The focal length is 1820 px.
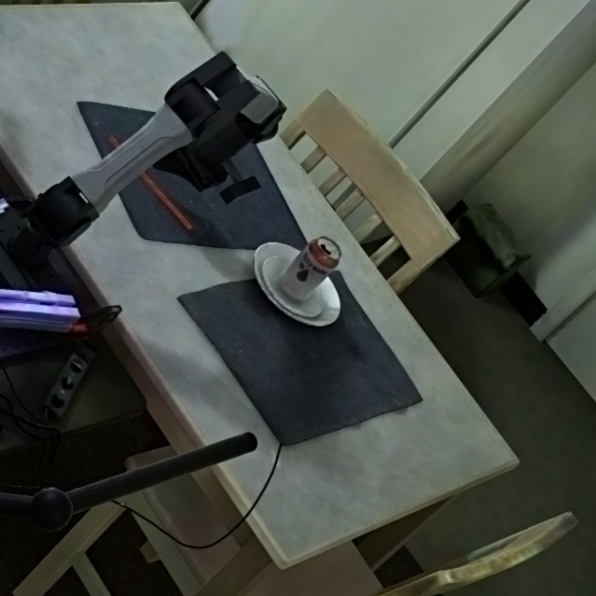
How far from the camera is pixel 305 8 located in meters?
5.067

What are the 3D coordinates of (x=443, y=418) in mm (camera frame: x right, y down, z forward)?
(273, 226, 3417)

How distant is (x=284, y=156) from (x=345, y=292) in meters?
0.355

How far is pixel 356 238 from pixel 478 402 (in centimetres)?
137.0

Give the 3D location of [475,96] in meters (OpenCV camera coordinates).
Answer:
(0.470, -0.534, 4.819)

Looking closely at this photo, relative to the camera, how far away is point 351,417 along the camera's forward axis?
3.231 metres

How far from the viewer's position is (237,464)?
296.6 centimetres

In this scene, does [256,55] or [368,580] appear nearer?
[368,580]

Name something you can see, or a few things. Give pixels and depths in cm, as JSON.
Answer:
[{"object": "drink can", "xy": [309, 273], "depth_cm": 329.4}, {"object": "table mat", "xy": [298, 363], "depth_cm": 324.4}]

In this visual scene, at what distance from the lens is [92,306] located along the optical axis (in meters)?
3.106

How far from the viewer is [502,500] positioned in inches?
186.75

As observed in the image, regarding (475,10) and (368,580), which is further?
(475,10)

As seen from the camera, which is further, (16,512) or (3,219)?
(3,219)

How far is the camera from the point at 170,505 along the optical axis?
10.730ft

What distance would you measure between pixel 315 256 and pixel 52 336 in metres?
0.578

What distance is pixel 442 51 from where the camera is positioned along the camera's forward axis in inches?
191.06

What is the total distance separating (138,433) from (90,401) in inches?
46.39

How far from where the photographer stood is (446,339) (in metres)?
5.081
